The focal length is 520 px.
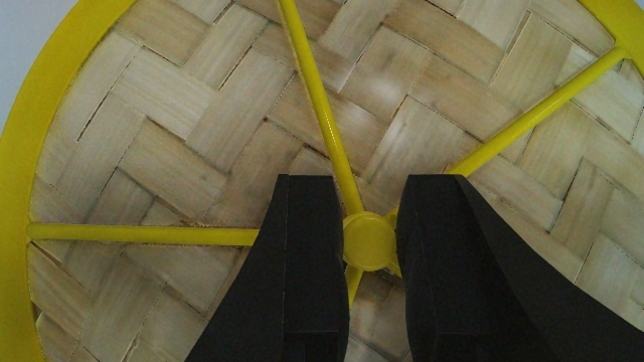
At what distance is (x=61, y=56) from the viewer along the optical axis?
0.150 m

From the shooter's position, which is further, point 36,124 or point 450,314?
point 36,124

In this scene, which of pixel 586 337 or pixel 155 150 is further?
pixel 155 150

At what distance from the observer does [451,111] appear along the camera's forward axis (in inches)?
5.25

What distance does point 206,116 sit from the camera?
0.446ft

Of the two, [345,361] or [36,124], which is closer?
[345,361]

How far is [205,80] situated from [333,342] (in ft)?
0.275

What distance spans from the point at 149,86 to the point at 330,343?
0.302ft

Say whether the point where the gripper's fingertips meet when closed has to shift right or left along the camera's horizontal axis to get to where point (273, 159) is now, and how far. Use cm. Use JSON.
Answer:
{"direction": "left", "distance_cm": 2.3}

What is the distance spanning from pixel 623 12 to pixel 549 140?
4.9 centimetres

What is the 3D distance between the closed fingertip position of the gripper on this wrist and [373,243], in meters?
0.010

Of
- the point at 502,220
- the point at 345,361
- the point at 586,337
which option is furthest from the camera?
the point at 345,361

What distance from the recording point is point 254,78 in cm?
13.6

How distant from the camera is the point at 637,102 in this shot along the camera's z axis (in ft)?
0.483

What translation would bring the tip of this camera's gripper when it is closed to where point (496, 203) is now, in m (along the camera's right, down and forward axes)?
(0.034, -0.001, 0.012)

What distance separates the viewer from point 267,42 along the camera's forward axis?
0.456 feet

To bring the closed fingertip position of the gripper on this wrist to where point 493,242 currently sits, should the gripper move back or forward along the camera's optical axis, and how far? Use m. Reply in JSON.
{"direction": "back", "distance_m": 0.033}

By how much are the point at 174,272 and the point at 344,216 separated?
4.6 cm

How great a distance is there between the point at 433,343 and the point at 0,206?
0.417ft

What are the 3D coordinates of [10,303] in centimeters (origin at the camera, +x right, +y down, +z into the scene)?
(-8.7, 3.4, 14.5)

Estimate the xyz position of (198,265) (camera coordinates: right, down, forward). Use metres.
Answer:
(-0.031, 0.021, 0.131)

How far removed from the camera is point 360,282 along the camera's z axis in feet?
0.413

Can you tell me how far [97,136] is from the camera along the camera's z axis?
0.143 meters

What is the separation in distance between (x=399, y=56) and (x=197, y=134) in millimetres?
56

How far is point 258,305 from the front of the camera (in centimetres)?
8.2

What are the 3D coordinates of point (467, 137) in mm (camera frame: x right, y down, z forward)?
(37, -11, 133)

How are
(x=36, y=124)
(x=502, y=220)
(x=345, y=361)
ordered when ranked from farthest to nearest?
(x=36, y=124) > (x=345, y=361) > (x=502, y=220)
